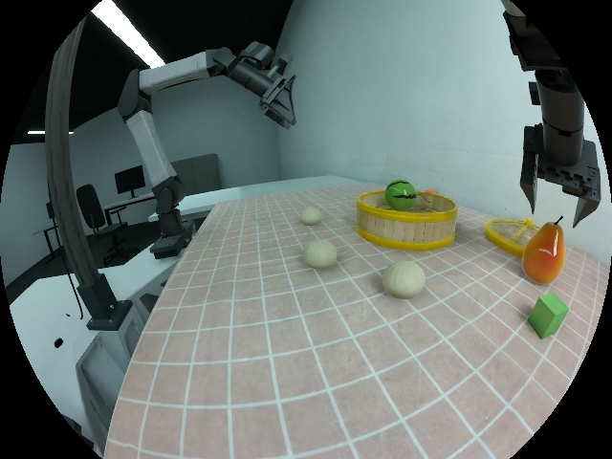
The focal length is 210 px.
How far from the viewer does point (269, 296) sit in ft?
0.83

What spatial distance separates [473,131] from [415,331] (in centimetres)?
62.8

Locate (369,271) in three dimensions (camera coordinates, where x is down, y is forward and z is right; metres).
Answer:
(0.058, 0.283, 0.089)

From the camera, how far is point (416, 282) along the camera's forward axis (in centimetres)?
20.6

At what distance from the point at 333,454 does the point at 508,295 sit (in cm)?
26.7

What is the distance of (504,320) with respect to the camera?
0.14m

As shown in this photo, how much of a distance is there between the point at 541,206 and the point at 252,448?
0.68m

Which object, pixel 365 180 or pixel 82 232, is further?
pixel 365 180

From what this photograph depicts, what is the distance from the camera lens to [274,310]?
22.8 cm

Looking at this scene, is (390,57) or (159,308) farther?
(390,57)

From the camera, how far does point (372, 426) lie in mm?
94

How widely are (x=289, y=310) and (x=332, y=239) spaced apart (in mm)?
206

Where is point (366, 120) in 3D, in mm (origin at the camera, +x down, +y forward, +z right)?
(-587, 1009, 328)

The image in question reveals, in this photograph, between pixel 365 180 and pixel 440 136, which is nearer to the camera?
pixel 440 136

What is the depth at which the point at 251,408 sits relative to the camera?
11.4cm

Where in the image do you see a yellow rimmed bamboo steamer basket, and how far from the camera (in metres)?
(416,225), 0.313 metres

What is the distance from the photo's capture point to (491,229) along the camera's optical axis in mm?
322

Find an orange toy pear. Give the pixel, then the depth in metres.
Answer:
[536,264], 0.164 metres

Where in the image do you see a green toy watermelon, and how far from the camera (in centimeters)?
(404, 196), 40.8 centimeters

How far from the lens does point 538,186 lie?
0.935 ft

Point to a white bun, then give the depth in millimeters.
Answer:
(402, 282), 210 millimeters
